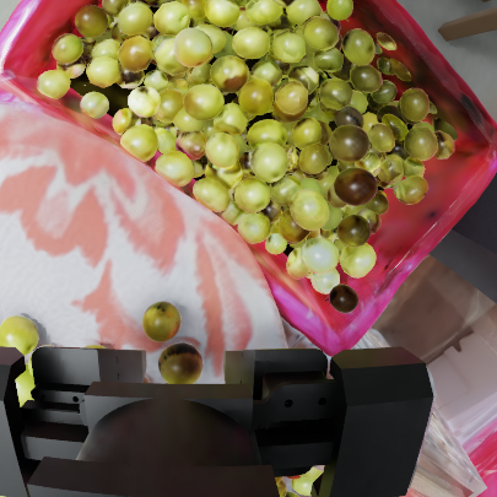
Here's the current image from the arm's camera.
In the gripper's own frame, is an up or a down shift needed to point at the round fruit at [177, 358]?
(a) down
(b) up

a

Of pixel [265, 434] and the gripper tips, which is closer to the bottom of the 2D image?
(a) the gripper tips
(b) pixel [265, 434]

b

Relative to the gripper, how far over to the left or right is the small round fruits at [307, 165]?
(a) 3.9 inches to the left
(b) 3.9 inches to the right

b

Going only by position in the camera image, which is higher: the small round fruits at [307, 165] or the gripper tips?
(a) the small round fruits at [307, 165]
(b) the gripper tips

a

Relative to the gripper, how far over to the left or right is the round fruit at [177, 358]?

0.3 inches to the left

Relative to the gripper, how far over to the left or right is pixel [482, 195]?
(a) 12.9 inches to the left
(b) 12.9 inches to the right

b

